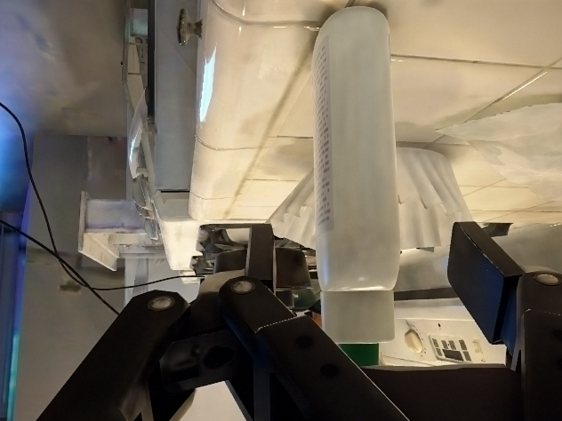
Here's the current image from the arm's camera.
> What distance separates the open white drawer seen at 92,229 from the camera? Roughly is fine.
approx. 53 inches
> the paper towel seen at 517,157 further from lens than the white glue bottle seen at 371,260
yes
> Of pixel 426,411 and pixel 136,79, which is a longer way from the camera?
pixel 136,79
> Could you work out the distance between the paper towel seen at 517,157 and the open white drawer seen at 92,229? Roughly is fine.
approx. 47 inches
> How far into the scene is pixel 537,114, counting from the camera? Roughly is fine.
approx. 11 inches
